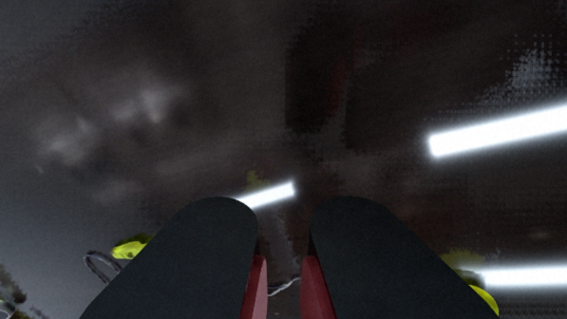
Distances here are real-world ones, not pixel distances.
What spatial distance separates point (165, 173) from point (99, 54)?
0.213ft

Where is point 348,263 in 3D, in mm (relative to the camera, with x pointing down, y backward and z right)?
(26, -82, 16)

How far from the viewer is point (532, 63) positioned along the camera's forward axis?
104 millimetres

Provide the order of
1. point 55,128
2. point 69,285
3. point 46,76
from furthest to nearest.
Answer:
point 69,285 > point 55,128 > point 46,76

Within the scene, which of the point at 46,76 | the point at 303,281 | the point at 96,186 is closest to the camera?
the point at 303,281

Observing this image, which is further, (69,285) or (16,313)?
(16,313)

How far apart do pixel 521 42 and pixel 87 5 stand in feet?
0.501

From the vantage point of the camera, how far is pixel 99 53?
0.143m

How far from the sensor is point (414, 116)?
0.123 m

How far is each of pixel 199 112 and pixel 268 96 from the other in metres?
0.034

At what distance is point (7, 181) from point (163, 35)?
0.186m

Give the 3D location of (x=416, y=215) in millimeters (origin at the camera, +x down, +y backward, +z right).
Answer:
(25, -149, 59)

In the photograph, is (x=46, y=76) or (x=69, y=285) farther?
(x=69, y=285)

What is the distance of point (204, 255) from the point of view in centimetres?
8.3

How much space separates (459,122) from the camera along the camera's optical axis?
0.394 ft

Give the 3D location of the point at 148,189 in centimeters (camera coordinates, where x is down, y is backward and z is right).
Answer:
(1.7, -18.9, -7.8)

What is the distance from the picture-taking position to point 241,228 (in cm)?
9.1

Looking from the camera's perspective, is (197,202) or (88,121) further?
(88,121)

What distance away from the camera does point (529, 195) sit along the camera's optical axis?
12.9 centimetres

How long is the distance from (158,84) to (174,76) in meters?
0.010

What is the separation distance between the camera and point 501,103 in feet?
0.369

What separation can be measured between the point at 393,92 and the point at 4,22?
0.558ft

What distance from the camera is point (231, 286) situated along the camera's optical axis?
3.02 inches
